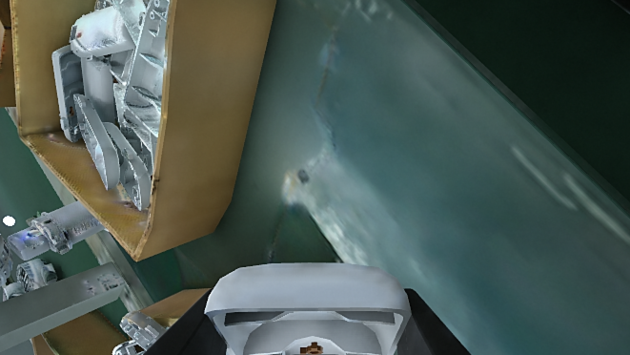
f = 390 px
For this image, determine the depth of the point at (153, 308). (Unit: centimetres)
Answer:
34.3 centimetres
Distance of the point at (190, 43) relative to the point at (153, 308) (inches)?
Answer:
9.3 inches
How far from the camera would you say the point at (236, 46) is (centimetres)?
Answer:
24.6 centimetres
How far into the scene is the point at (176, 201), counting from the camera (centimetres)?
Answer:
27.3 centimetres
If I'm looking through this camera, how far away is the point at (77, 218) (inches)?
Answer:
15.6 inches
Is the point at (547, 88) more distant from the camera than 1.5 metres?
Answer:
nope
